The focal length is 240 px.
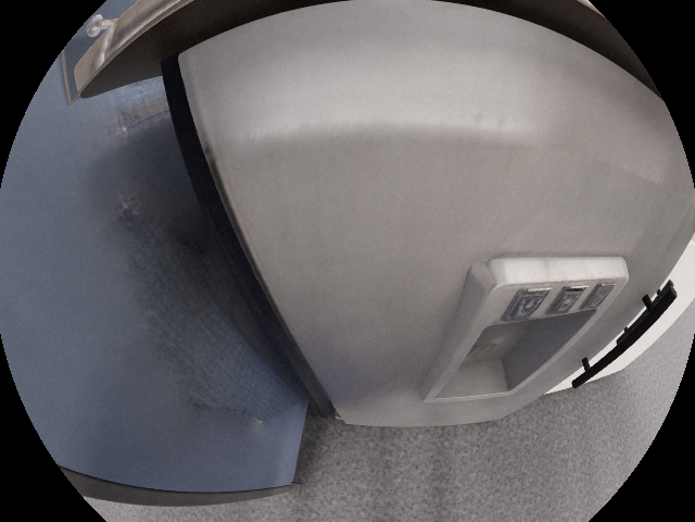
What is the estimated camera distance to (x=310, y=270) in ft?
0.38

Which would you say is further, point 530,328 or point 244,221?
point 530,328

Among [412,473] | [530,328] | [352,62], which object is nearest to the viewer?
[352,62]

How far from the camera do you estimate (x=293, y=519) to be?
0.28m

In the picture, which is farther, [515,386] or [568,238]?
[515,386]

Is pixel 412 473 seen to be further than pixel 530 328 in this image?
Yes

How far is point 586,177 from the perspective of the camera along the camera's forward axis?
0.198 ft

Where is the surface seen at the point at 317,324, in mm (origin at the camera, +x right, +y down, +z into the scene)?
(-19, 40, 149)

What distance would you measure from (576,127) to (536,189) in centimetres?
3.0

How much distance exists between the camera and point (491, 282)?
92 millimetres

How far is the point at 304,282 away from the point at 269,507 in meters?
0.54

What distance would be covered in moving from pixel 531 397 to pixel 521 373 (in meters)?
0.17

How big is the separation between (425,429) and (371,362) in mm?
391

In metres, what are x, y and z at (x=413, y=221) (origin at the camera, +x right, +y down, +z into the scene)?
(0.025, -0.015, 0.090)

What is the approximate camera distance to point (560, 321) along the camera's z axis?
13.4 cm

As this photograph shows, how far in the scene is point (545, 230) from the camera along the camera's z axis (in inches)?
3.20

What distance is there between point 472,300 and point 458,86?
0.09m

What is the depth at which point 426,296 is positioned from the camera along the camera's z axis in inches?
4.66

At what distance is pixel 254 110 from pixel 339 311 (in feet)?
0.35

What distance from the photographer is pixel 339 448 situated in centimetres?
40.4

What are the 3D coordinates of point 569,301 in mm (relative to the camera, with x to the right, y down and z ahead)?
(117, 22, 90)

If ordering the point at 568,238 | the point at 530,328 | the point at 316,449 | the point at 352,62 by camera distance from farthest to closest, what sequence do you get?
the point at 316,449 → the point at 530,328 → the point at 568,238 → the point at 352,62

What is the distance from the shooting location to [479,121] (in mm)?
60
